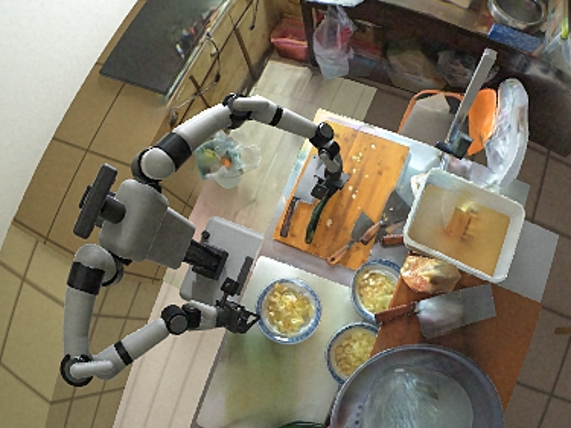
camera range to the large metal basin seen at (395,419) ... 92.1 centimeters.
camera range to the white tub seen at (445,217) ... 108.8 centimeters.
camera range to the wooden cutting board seen at (375,183) ... 146.0 centimeters.
camera range to pixel (221,127) ... 110.8 centimeters.
camera range to pixel (440,296) ... 103.6 centimeters.
